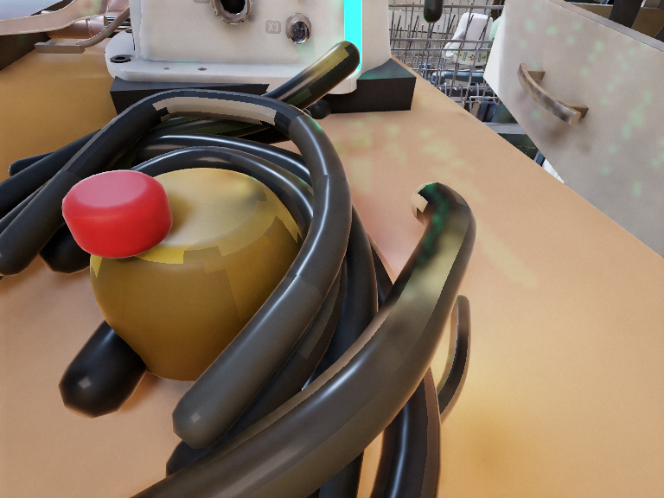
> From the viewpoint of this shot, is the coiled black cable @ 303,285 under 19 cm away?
Yes
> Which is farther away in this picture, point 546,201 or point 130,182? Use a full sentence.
Comparing how far point 546,201 and point 130,182 are from the camera, the farther is point 546,201.
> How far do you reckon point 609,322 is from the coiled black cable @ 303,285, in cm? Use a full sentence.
In the real scene, point 609,322 and the coiled black cable @ 303,285 are separated by 12.4 cm, point to point.
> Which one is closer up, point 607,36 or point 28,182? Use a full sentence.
Checking point 607,36 against point 28,182, the one with less depth is point 28,182.
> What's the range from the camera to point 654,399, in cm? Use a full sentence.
Point 654,399 has a depth from the camera of 11.8 cm.
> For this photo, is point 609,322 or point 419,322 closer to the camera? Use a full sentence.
Of point 609,322 and point 419,322, the one in front from the camera's view is point 419,322.
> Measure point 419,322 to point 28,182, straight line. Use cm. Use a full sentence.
The distance of point 419,322 from point 28,182 is about 16.7 cm.
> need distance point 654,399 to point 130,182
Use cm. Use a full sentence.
Point 654,399 and point 130,182 are 16.3 cm apart.
